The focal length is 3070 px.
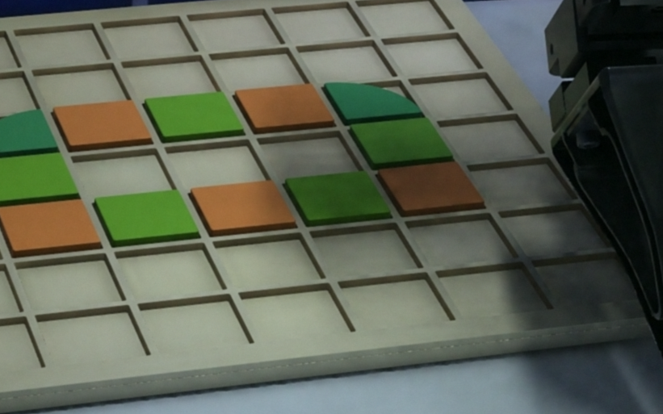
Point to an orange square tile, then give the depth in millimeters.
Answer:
(291,105), 963 millimeters

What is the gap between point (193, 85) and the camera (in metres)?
0.98

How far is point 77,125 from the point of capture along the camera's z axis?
0.94 m

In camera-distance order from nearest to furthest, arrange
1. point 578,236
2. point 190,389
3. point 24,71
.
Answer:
point 190,389 < point 578,236 < point 24,71

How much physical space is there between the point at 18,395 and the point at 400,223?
14.3 cm

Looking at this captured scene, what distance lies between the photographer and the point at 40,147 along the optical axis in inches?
36.66

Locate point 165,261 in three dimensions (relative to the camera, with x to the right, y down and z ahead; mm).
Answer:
(-48, 16, 885)

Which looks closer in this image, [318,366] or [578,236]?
[318,366]

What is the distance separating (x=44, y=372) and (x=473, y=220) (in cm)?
15.4

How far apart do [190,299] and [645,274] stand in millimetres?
133

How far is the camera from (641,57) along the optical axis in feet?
2.64

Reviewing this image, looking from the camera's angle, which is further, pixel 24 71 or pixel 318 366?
pixel 24 71

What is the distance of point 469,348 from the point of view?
33.61 inches

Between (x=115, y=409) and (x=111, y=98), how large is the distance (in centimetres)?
17.0

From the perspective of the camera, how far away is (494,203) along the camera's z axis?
924 millimetres

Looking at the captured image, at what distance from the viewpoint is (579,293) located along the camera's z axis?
88.0 centimetres

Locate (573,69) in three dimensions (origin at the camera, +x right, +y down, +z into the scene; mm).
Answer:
(65, -37, 820)

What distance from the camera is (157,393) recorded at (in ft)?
2.73

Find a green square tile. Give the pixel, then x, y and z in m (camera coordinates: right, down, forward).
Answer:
[184,115], at (-0.046, -0.029, 0.954)
